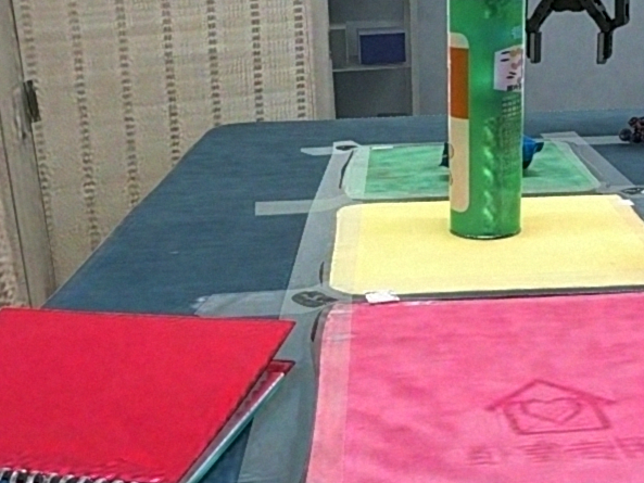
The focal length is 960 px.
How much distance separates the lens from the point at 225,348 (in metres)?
0.592

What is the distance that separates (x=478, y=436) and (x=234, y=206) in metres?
0.574

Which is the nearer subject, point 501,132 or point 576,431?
point 576,431

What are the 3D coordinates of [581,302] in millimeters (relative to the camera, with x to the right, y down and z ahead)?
(191, 45, 697)

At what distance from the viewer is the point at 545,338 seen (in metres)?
0.638

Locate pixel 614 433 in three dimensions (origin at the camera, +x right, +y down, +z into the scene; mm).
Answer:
(157, 103, 504)

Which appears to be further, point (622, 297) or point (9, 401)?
point (622, 297)

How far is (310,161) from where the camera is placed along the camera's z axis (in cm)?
123.9

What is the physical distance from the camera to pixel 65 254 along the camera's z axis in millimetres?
1588

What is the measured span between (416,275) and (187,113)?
86.4cm

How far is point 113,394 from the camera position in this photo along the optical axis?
55.4cm

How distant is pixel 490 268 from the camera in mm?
779

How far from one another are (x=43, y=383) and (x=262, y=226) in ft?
1.346

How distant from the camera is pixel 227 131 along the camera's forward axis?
147.6 centimetres

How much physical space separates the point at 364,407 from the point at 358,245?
321 mm

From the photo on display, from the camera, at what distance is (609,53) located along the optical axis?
1.163m

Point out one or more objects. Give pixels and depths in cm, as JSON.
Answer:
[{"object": "red spiral notebook", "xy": [168, 397], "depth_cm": 54.7}, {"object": "green chip can", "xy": [496, 98], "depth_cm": 81.7}]
